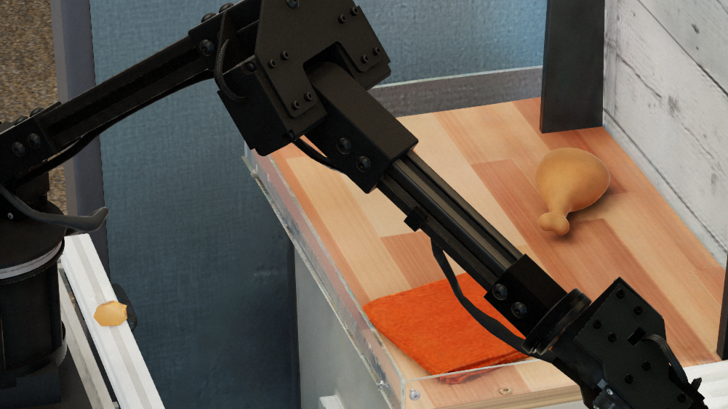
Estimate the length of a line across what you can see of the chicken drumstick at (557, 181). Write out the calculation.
True size: about 4.5 cm
Edges: (538, 164), (585, 207)
Size in the image = sqrt((585 - 538)^2 + (207 - 164)^2) = 64 px
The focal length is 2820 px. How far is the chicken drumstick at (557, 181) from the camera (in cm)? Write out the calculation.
Distance from the camera = focal length * true size / size in the image = 2820 * 4.5 / 64 = 198.3 cm
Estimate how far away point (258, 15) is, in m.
1.45
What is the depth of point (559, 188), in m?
1.87
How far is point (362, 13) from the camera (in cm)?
149.1
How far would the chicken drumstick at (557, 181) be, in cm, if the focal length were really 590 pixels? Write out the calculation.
Distance from the camera = focal length * true size / size in the image = 590 * 4.5 / 64 = 41.5 cm
